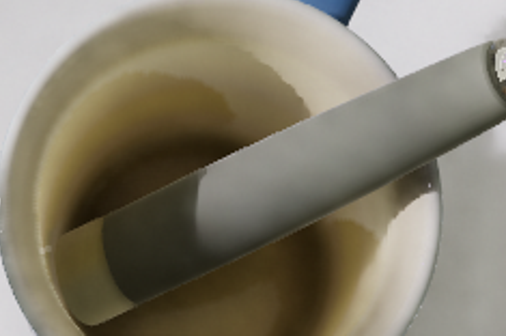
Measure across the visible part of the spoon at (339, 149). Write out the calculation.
True span ≈ 1.3 cm
Edges: (321, 112), (363, 197)
Span in the image = √((363 − 321)² + (197 − 112)²) = 95 px
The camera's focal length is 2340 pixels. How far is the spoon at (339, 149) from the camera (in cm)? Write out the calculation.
Depth = focal length × true span ÷ span in the image = 2340 × 1.3 ÷ 95 = 32.0 cm
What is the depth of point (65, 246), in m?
0.37
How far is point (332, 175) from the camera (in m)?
0.33
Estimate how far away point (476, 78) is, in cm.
30.8
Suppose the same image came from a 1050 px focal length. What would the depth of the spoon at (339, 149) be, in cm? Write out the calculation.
Depth = focal length × true span ÷ span in the image = 1050 × 1.3 ÷ 95 = 14.4 cm
